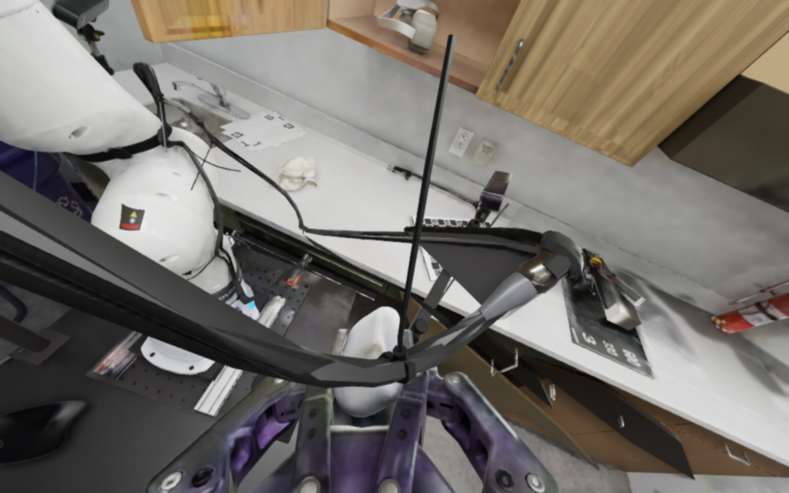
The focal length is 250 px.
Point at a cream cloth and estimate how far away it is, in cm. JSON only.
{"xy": [301, 169], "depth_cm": 96.8}
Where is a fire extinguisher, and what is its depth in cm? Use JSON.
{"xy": [749, 314], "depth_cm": 108.7}
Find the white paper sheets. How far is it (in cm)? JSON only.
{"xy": [256, 136], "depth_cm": 110.2}
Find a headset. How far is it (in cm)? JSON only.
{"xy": [416, 25], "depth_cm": 65.7}
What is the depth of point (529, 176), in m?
1.10
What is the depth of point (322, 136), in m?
1.25
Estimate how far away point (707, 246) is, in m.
1.06
